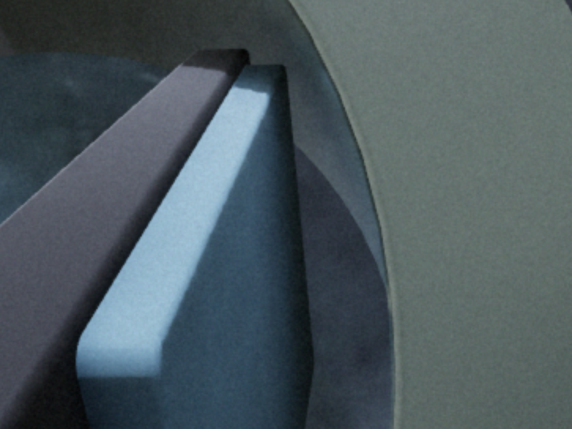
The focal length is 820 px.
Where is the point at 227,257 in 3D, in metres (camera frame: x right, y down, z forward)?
(-0.003, 0.002, 0.042)

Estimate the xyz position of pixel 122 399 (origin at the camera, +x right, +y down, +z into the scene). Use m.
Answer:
(-0.006, 0.007, 0.031)

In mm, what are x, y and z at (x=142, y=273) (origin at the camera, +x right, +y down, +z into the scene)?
(-6, 2, 35)

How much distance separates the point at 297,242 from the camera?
2.62 inches

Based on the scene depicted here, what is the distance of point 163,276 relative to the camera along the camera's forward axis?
0.113 ft

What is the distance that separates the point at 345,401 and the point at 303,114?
0.108m

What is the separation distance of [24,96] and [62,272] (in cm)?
16.8

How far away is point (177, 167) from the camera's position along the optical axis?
0.145 feet

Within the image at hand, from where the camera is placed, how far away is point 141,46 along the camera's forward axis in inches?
4.06

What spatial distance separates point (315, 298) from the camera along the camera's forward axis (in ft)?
0.596

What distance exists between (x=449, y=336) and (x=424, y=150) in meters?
0.011

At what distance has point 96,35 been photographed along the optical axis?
10.4 centimetres

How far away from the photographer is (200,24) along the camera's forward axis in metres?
0.085

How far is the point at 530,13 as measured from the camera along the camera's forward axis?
0.160ft

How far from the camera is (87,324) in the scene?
3.2 cm
